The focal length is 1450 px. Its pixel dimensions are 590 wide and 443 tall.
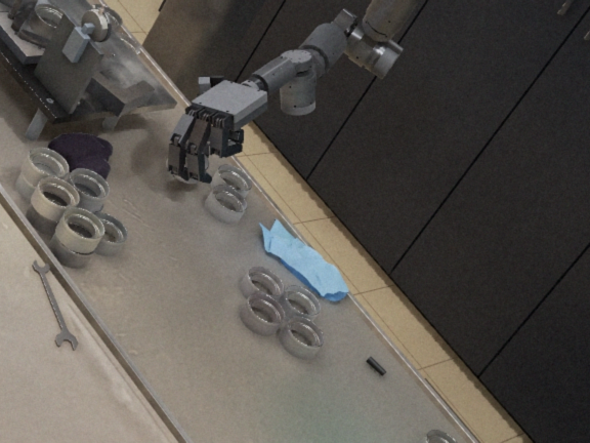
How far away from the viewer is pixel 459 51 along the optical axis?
3951mm

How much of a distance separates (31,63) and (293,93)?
0.497m

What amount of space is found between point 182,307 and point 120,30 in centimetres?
77.6

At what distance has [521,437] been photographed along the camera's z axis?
13.161ft

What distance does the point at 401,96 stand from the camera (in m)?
4.094

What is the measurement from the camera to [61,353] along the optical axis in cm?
212.7

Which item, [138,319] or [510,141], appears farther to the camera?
[510,141]

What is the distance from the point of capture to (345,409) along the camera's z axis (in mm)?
2371

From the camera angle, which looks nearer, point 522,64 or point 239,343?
point 239,343

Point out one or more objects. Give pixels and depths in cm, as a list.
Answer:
- metal ring (307, 353): 240.3 cm
- piled ring (73, 259): 227.1 cm
- blue cloth (327, 279): 257.4 cm

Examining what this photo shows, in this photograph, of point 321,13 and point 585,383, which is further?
point 321,13

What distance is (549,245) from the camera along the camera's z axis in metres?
3.842

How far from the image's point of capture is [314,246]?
4.195m

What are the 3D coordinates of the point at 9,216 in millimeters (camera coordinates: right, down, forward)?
(-453, -7, 2298)

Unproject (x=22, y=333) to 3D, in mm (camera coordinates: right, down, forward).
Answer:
(-399, 164, 2115)

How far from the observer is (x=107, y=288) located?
2290mm

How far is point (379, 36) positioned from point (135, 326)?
2.904 feet

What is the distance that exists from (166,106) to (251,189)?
23.2 cm
